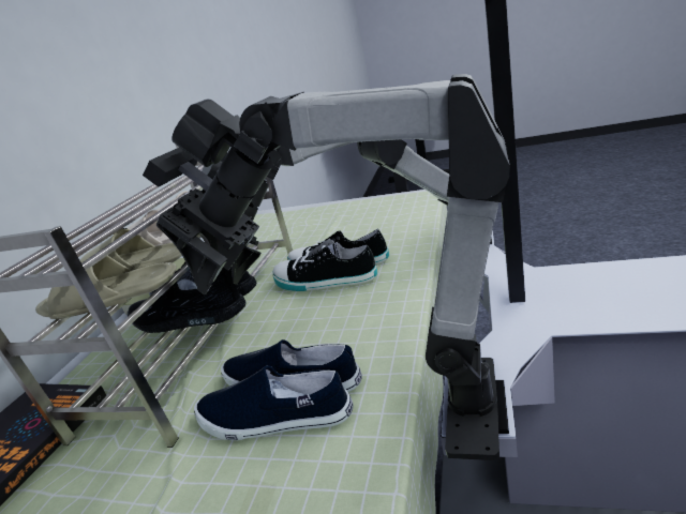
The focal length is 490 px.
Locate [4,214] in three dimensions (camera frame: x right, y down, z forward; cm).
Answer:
(-69.6, -8.7, 100.7)

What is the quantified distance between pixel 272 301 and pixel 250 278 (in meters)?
0.119

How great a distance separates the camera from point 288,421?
0.754 m

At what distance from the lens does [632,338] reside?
0.839 metres

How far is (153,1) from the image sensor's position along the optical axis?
1548 mm

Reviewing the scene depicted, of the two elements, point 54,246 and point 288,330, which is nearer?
point 54,246

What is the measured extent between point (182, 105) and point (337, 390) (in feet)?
4.177

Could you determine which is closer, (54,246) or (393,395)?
(54,246)

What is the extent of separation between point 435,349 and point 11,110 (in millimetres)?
1015

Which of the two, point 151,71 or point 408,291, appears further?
point 151,71

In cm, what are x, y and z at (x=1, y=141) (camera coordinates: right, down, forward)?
(-70.8, -23.9, 101.5)

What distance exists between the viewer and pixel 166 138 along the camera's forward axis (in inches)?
60.91

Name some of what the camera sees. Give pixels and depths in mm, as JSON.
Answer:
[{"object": "metal shoe rack", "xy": [108, 329], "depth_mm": 693}, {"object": "dark blue slip-on shoe", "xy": [293, 402], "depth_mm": 736}, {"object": "black canvas shoe", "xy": [332, 267], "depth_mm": 1156}]

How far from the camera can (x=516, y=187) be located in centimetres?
85.3

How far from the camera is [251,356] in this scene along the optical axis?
0.872m

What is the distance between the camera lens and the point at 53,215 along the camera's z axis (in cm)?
111.8

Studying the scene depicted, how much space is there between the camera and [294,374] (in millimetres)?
795

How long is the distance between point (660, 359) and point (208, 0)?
188.7 centimetres
